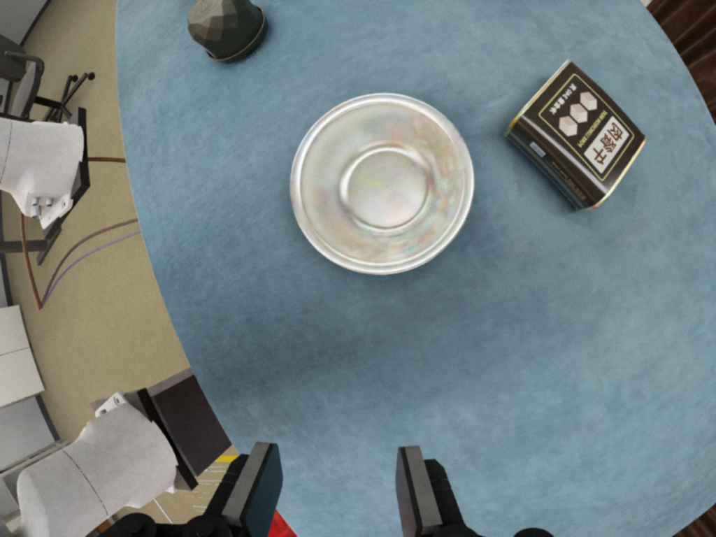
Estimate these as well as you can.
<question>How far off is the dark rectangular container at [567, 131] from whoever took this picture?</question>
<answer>~17.9 cm</answer>
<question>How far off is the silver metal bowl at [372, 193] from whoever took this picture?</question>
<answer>~26.2 cm</answer>
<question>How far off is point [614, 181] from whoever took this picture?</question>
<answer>~17.3 cm</answer>
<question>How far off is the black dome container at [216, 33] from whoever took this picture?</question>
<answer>~22.8 cm</answer>
